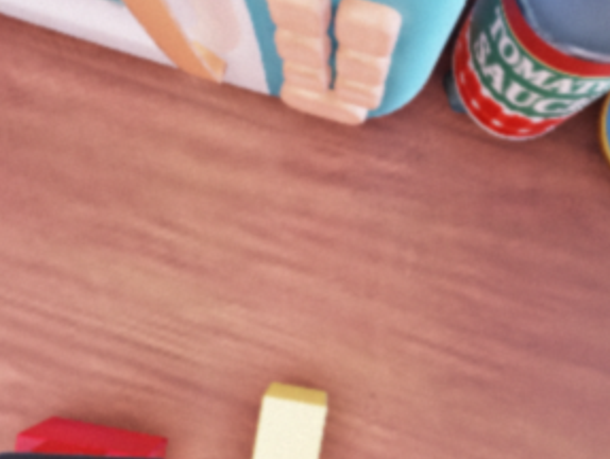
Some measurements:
The camera sees the surface at (x=117, y=185) at a depth of 250 millimetres.
The distance between the lens and the yellow rectangular block at (x=294, y=430) is 204 millimetres.
From the lens, the surface at (x=86, y=56) is about 258 millimetres away.
The range from the camera to the surface at (x=173, y=319) is 241 millimetres.
